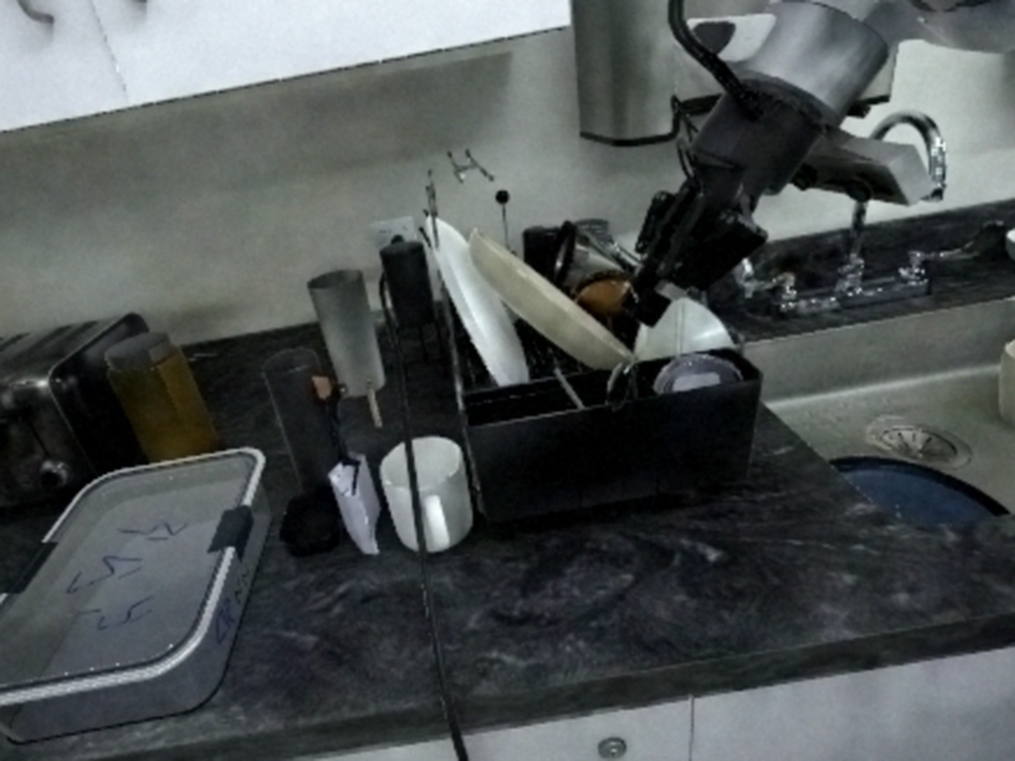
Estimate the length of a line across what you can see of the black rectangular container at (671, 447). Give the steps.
Real size ≈ 25.3 cm
Edges: (472, 458), (758, 409)
Size in pixels = √((758 - 472)² + (458 - 409)²) = 290 px
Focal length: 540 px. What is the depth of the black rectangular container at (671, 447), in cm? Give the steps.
Distance = focal length × real size / size in pixels = 540 × 25.3 / 290 = 47.1 cm
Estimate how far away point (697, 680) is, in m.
0.422
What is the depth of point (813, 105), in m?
0.364
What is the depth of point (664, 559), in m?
0.501
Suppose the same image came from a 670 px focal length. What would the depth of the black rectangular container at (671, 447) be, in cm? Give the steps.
Distance = focal length × real size / size in pixels = 670 × 25.3 / 290 = 58.5 cm
